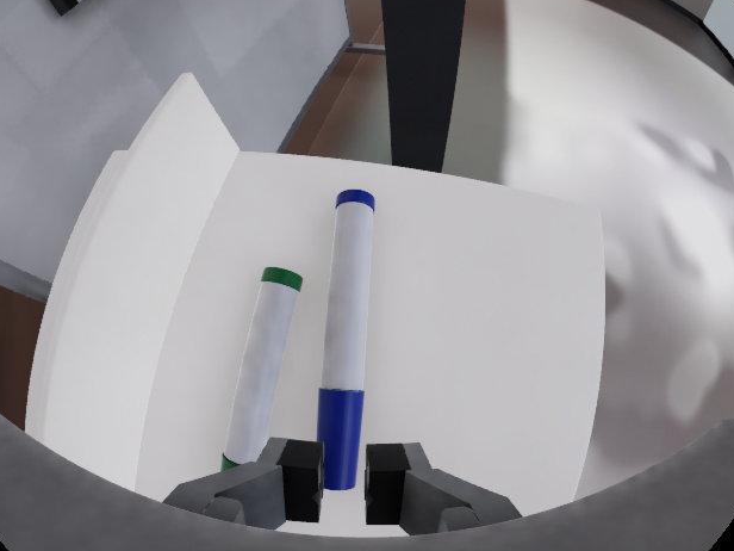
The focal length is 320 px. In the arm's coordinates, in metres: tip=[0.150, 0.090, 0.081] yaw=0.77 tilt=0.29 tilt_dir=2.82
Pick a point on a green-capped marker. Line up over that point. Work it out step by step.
Green-capped marker: at (281, 285)
Going straight down, the gripper lands at: (359, 436)
Gap right in the picture: about -0.035 m
Gap up in the picture: about 0.062 m
Picture right, in the arm's axes = (cos(yaw), sin(yaw)) = (cos(0.77), sin(0.77)) = (0.718, 0.696)
Picture up, in the arm's axes = (-sin(yaw), cos(yaw)) = (-0.696, 0.718)
Move = gap right * picture right + gap up * picture up = -0.035 * (0.718, 0.696) + 0.062 * (-0.696, 0.718) = (-0.068, 0.020) m
Target = tip + move = (0.150, 0.090) + (-0.068, 0.020) = (0.082, 0.110) m
Distance to move = sqrt((-0.068)^2 + 0.020^2) = 0.071 m
Lined up to begin with (within 0.02 m)? 0.071 >= 0.02, so no
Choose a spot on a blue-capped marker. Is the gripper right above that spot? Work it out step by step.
Blue-capped marker: at (355, 214)
Going straight down, the gripper lands at: (359, 436)
Gap right in the picture: about -0.004 m
Gap up in the picture: about 0.094 m
Picture right, in the arm's axes = (cos(yaw), sin(yaw)) = (cos(0.77), sin(0.77)) = (0.718, 0.696)
Picture up, in the arm's axes = (-sin(yaw), cos(yaw)) = (-0.696, 0.718)
Move = gap right * picture right + gap up * picture up = -0.004 * (0.718, 0.696) + 0.094 * (-0.696, 0.718) = (-0.068, 0.065) m
Target = tip + move = (0.150, 0.090) + (-0.068, 0.065) = (0.082, 0.155) m
Distance to move = sqrt((-0.068)^2 + 0.065^2) = 0.094 m
Lined up (within 0.02 m)? 0.094 >= 0.02, so no
